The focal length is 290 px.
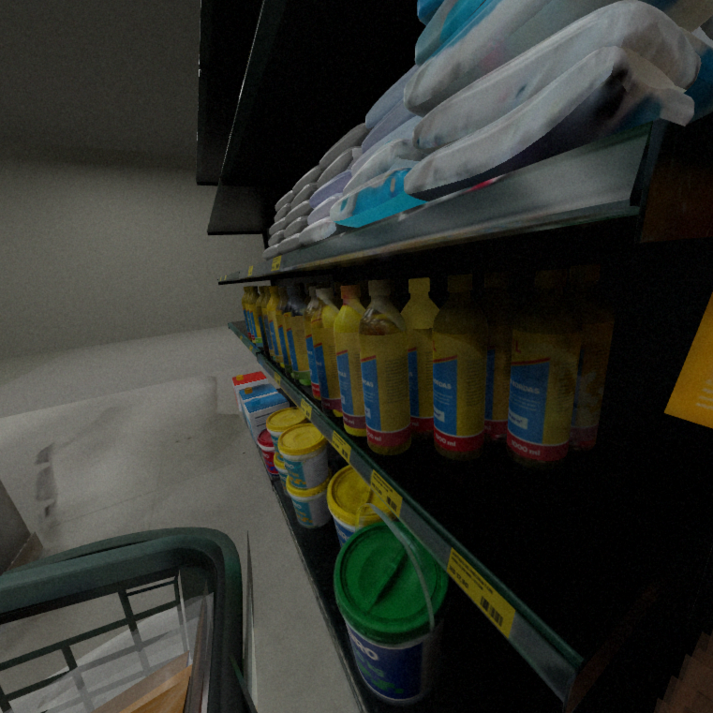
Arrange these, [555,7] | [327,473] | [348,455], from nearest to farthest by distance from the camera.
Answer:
1. [555,7]
2. [348,455]
3. [327,473]

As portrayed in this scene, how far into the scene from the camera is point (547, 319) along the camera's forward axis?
0.367 metres

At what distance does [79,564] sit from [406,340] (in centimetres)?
42.1

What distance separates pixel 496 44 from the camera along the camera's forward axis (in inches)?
6.92

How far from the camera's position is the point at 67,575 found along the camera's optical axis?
0.234 m

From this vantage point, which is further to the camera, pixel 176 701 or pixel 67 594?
pixel 67 594

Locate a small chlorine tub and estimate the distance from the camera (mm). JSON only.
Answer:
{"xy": [311, 446], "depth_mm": 1066}

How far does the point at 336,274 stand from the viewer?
55.14 inches

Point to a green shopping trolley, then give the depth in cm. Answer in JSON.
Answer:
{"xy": [220, 570], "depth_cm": 24.0}

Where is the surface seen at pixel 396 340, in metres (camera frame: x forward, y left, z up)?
(0.438, -0.061, 0.024)

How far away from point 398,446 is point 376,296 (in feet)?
0.807

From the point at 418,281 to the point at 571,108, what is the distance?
1.058ft

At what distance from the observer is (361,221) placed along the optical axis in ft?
1.182

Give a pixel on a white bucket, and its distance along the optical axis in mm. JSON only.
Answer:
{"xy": [398, 607], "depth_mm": 635}

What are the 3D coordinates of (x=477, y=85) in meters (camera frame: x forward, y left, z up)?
(0.192, -0.080, 0.179)

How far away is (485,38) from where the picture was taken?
7.01 inches

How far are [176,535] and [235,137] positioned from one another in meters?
0.962

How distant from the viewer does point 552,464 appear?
414 millimetres

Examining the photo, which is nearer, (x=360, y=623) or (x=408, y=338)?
(x=408, y=338)

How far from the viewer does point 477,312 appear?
406mm
